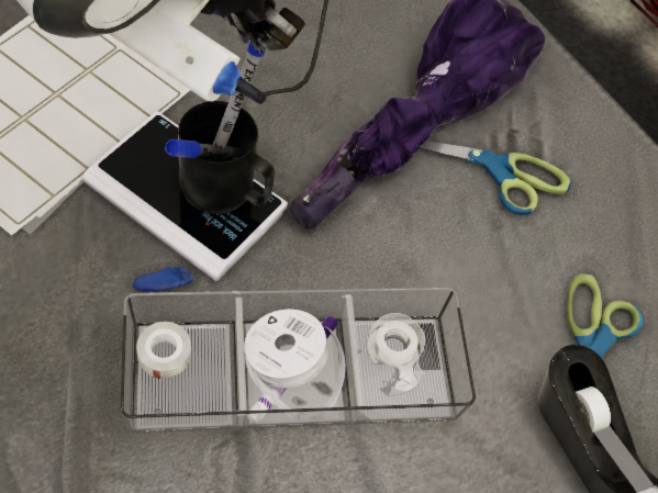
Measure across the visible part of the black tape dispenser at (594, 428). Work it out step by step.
Physical size ≈ 7.1 cm
Edge pixels: (560, 445), (623, 414)
Size in the image = √((623 − 560)² + (445 − 414)²) = 70 px
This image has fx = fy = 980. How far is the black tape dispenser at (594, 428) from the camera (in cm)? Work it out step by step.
Depth = focal length × physical size / size in the image = 980 × 7.1 / 70 = 99.4 cm
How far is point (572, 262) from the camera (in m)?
1.11
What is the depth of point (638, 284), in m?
1.11
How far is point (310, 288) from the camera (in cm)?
105.2
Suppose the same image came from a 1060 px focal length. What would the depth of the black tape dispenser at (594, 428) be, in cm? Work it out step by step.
Depth = focal length × physical size / size in the image = 1060 × 7.1 / 70 = 107.5 cm
